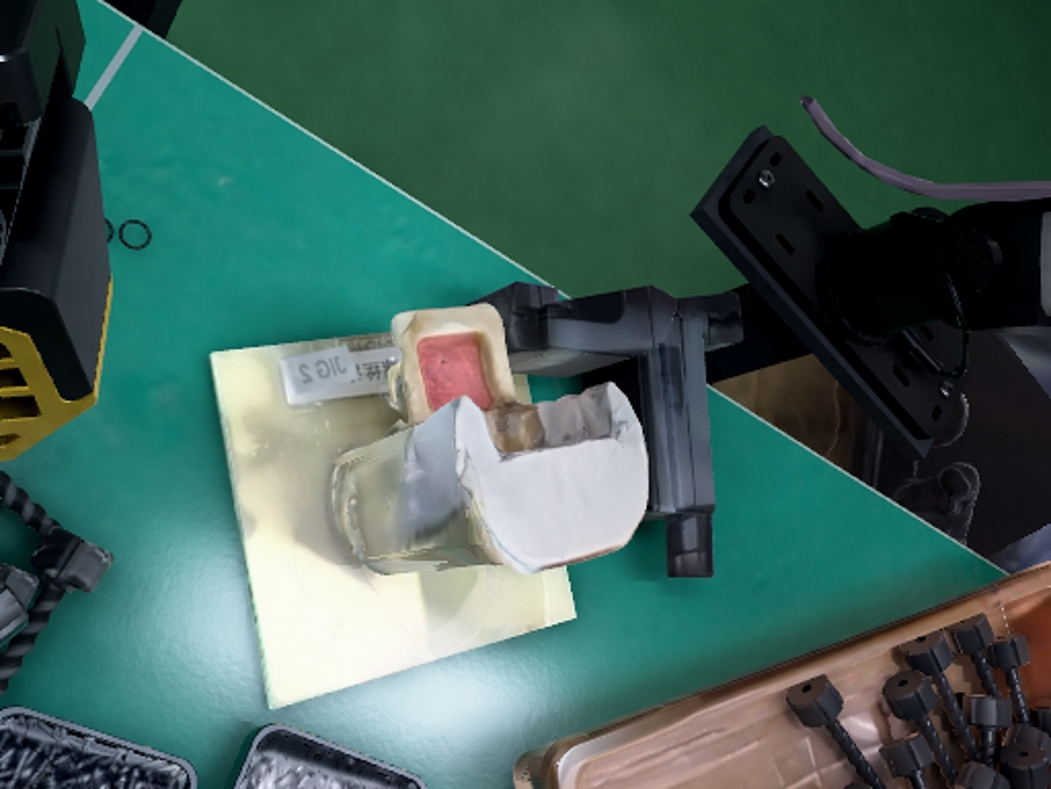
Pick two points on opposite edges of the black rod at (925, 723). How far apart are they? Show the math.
True size: about 6.7 cm
Opposite edges: (896, 674), (957, 776)
Size in pixels = sqrt((957 - 896)^2 + (776 - 674)^2) = 119 px
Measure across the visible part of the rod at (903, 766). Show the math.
True size: about 2.6 cm
Opposite edges: (888, 775), (931, 753)
Size in pixels = sqrt((931 - 888)^2 + (775 - 753)^2) = 48 px
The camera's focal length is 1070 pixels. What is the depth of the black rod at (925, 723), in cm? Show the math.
Depth = focal length * true size / size in pixels = 1070 * 6.7 / 119 = 60.2 cm
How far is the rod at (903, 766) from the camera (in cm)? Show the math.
Depth = focal length * true size / size in pixels = 1070 * 2.6 / 48 = 58.0 cm
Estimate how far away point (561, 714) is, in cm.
50.8
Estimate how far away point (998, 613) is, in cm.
66.8
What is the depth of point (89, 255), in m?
0.197
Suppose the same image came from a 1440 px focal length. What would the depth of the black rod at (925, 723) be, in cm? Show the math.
Depth = focal length * true size / size in pixels = 1440 * 6.7 / 119 = 81.1 cm
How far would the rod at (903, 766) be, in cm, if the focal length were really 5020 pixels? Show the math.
Depth = focal length * true size / size in pixels = 5020 * 2.6 / 48 = 271.9 cm
